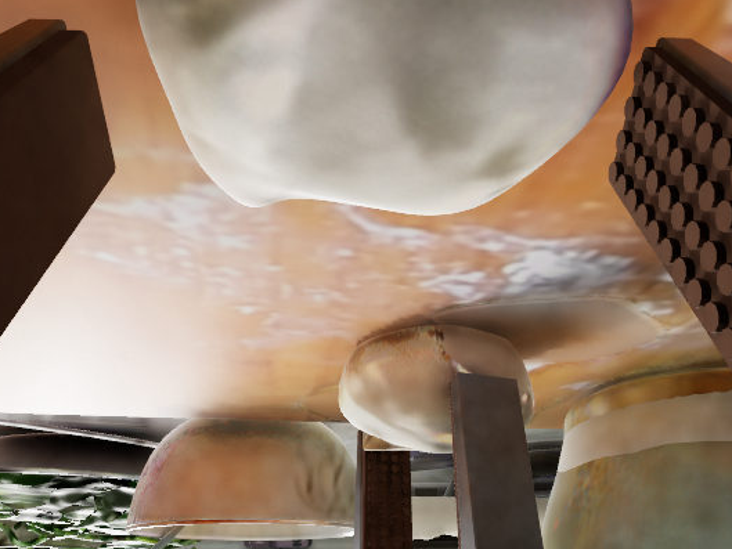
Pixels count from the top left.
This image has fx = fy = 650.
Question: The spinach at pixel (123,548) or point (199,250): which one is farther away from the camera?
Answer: spinach at pixel (123,548)

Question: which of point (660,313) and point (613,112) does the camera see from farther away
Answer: point (660,313)

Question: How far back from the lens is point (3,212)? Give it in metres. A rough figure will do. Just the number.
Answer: 0.06

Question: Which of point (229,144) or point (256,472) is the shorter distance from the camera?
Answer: point (229,144)

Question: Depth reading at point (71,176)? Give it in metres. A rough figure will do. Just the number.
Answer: 0.08

